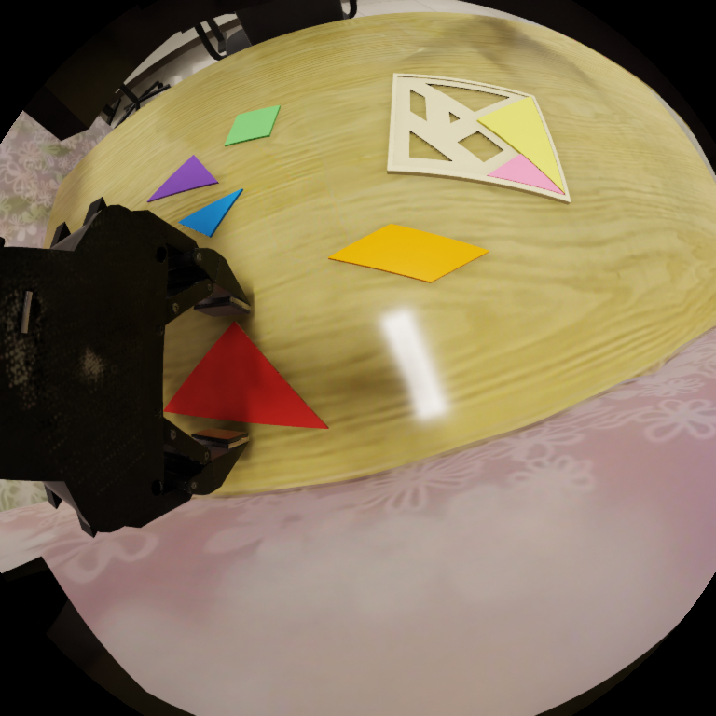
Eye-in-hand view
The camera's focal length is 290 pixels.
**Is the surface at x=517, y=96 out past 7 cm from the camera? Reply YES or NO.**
YES.

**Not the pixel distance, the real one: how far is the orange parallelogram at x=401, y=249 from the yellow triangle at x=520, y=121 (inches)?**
It comes to 6.4 in.

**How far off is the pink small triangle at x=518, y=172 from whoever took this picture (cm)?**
Maybe 14.5 cm.

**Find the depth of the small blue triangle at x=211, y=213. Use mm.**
Estimated at 171 mm.

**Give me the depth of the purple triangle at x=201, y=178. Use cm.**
I'd estimate 17.6 cm.

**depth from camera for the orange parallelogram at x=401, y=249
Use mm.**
Somewhere near 153 mm.

